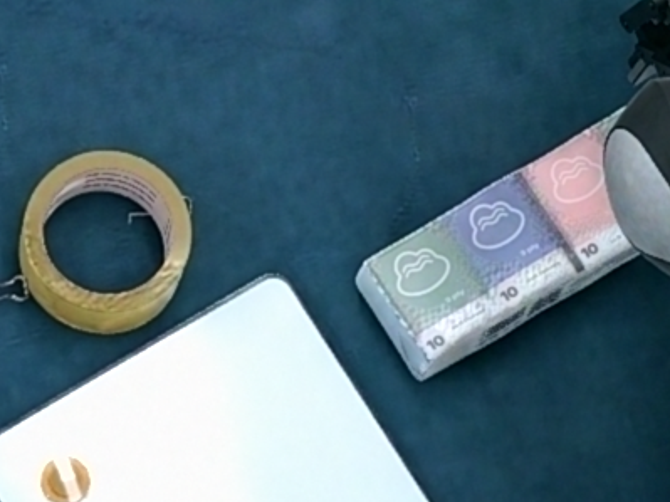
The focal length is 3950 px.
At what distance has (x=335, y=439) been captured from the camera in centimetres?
236.3

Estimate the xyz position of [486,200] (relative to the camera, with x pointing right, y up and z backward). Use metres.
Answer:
(0.090, 0.030, -2.376)

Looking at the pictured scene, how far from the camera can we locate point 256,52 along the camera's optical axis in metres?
2.429

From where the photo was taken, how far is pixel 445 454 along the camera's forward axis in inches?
93.60

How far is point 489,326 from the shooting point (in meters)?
2.360

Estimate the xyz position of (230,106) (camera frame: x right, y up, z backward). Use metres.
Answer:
(-0.064, 0.088, -2.417)

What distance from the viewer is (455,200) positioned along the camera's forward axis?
2.422 metres

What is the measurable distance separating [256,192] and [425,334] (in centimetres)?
14.4

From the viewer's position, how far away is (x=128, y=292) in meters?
2.321

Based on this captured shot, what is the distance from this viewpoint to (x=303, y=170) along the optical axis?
2413 mm

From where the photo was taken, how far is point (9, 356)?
92.60 inches
